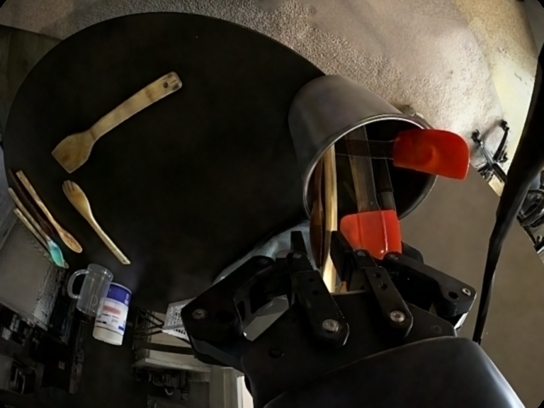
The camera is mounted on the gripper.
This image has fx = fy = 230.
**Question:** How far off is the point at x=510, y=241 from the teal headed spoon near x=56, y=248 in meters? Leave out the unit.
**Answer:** 1.464

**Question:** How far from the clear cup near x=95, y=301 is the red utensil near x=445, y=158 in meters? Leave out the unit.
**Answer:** 0.805

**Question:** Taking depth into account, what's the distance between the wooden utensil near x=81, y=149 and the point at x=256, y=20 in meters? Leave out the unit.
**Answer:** 0.832

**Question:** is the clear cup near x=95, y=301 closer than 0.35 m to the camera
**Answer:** No

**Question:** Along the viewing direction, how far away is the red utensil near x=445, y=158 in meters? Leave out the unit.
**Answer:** 0.137

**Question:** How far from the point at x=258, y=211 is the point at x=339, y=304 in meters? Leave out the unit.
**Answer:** 0.359

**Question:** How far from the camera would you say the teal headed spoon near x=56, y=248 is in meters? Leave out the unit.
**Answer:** 0.496

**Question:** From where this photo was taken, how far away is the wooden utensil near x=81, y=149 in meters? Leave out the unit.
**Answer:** 0.291

